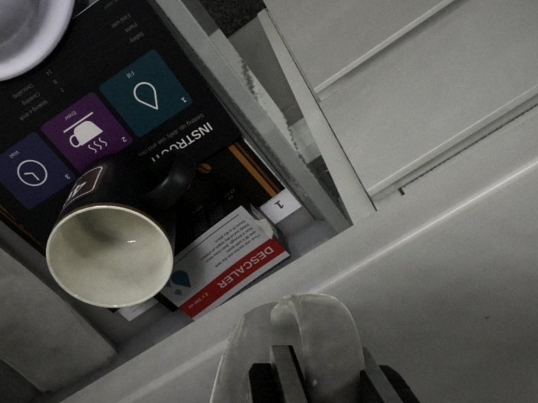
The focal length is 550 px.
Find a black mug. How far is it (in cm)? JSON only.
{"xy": [121, 241], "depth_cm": 47.7}
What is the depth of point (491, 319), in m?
0.311
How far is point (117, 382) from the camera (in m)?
0.344
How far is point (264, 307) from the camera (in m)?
0.227
